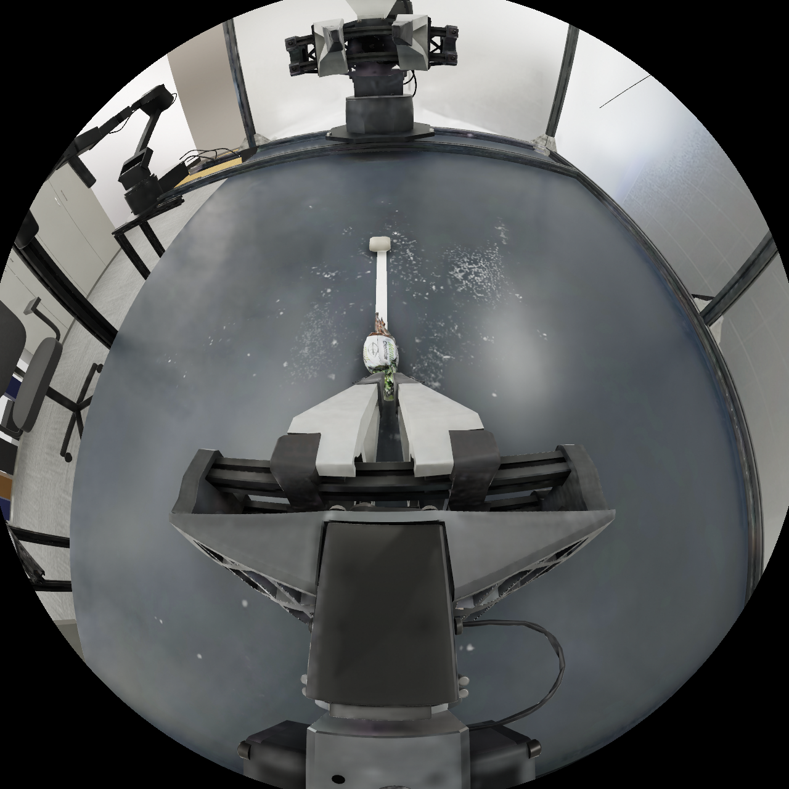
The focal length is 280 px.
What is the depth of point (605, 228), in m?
0.30
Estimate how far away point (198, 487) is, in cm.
7.7
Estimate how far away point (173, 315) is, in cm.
22.0
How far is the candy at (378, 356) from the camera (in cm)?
17.6
